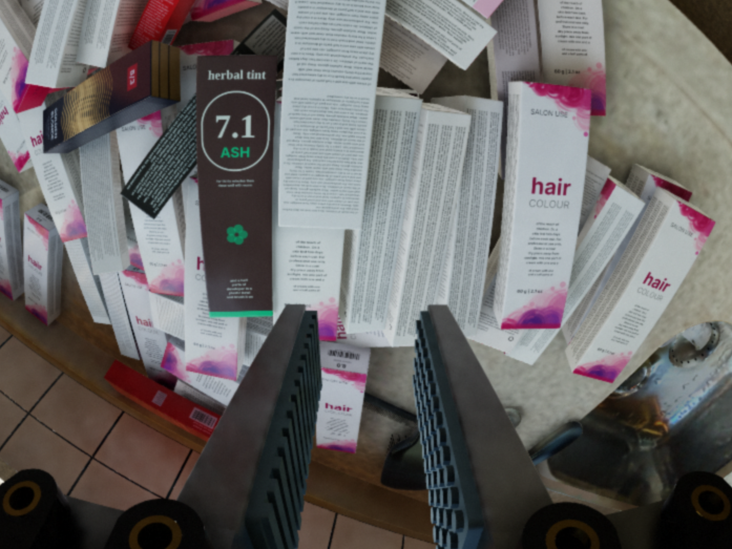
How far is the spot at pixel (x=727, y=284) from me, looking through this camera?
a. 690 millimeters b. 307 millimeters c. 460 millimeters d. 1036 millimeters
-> b
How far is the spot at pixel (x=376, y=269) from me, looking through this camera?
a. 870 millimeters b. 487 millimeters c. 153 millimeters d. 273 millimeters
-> d
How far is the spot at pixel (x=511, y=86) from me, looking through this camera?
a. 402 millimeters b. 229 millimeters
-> b
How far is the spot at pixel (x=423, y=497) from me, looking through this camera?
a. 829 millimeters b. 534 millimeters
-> b
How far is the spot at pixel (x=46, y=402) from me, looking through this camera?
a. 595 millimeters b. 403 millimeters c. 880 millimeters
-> b
